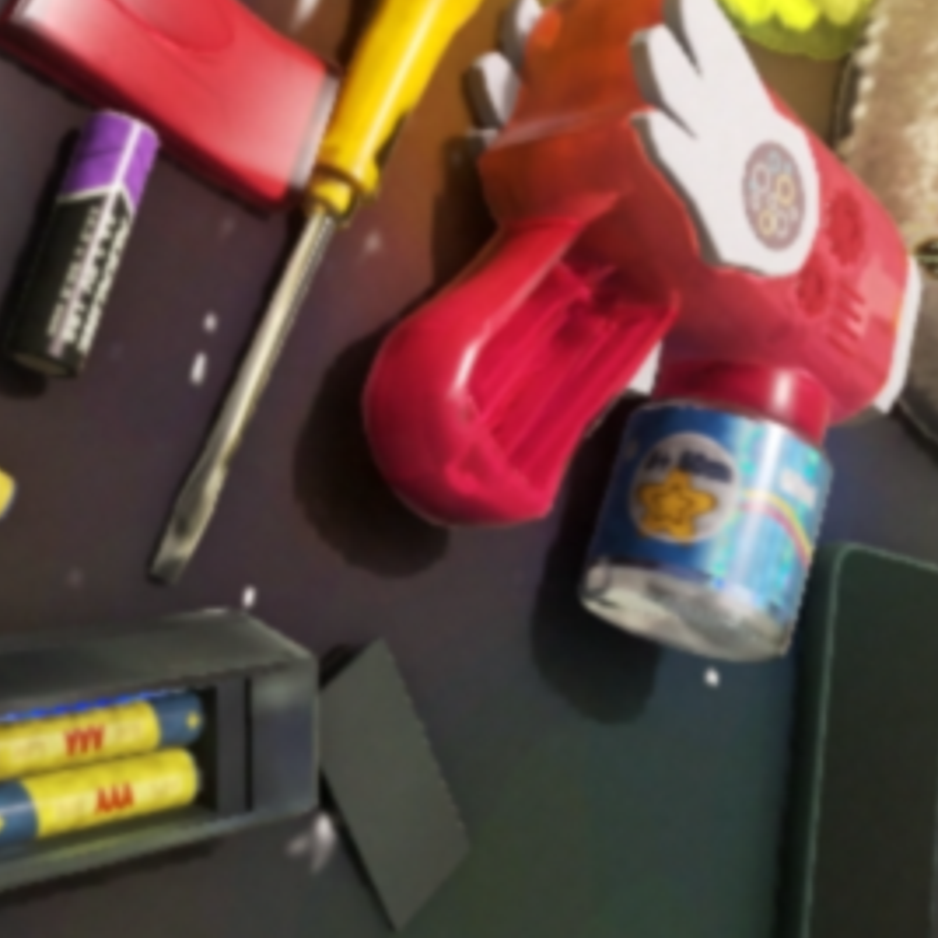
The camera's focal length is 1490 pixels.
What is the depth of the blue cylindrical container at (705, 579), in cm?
36.4
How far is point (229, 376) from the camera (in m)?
0.309
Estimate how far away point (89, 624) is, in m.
0.284
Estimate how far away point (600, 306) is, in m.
0.350
